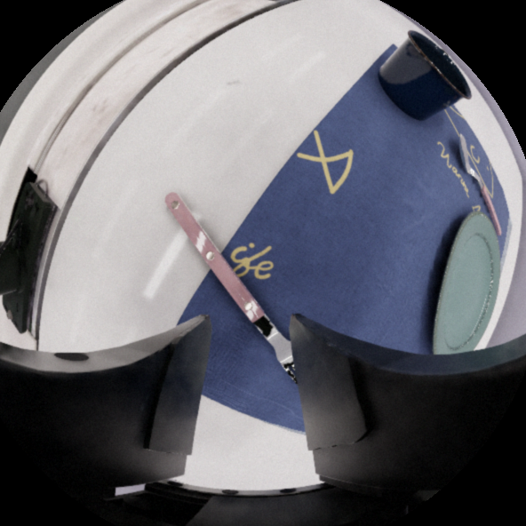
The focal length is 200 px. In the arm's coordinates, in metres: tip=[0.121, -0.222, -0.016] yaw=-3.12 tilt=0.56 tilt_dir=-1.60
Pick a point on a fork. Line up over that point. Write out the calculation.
Fork: at (215, 264)
Going straight down, the gripper lands at: (248, 284)
Error right in the image ~ -0.024 m
Error up in the image ~ 0.017 m
Image right, in the arm's axes = (cos(yaw), sin(yaw)) = (cos(-3.12), sin(-3.12)) = (-1.000, -0.022)
Image up, in the arm's axes = (-sin(yaw), cos(yaw)) = (0.022, -1.000)
Move = error right * image right + error up * image up = -0.024 * (-1.000, -0.022) + 0.017 * (0.022, -1.000) = (0.024, -0.016) m
New position = tip + move = (0.121, -0.222) + (0.024, -0.016) = (0.145, -0.238) m
Distance to move = sqrt(0.024**2 + (-0.016)**2) = 0.029 m
Lined up before moving (within 0.02 m)? 0.029 >= 0.02, so no
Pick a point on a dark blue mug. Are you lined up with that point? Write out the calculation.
Dark blue mug: at (397, 91)
Going straight down, the gripper lands at: (248, 284)
Error right in the image ~ 0.157 m
Error up in the image ~ 0.202 m
Image right, in the arm's axes = (cos(yaw), sin(yaw)) = (cos(-3.12), sin(-3.12)) = (-1.000, -0.022)
Image up, in the arm's axes = (-sin(yaw), cos(yaw)) = (0.022, -1.000)
Move = error right * image right + error up * image up = 0.157 * (-1.000, -0.022) + 0.202 * (0.022, -1.000) = (-0.153, -0.205) m
New position = tip + move = (0.121, -0.222) + (-0.153, -0.205) = (-0.032, -0.427) m
Distance to move = sqrt((-0.153)**2 + (-0.205)**2) = 0.256 m
Lined up (within 0.02 m)? 0.256 >= 0.02, so no
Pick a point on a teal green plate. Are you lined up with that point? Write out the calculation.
Teal green plate: at (477, 234)
Going straight down, the gripper lands at: (248, 284)
Error right in the image ~ 0.299 m
Error up in the image ~ 0.057 m
Image right, in the arm's axes = (cos(yaw), sin(yaw)) = (cos(-3.12), sin(-3.12)) = (-1.000, -0.022)
Image up, in the arm's axes = (-sin(yaw), cos(yaw)) = (0.022, -1.000)
Move = error right * image right + error up * image up = 0.299 * (-1.000, -0.022) + 0.057 * (0.022, -1.000) = (-0.298, -0.064) m
New position = tip + move = (0.121, -0.222) + (-0.298, -0.064) = (-0.177, -0.286) m
Distance to move = sqrt((-0.298)**2 + (-0.064)**2) = 0.305 m
Lined up (within 0.02 m)? 0.305 >= 0.02, so no
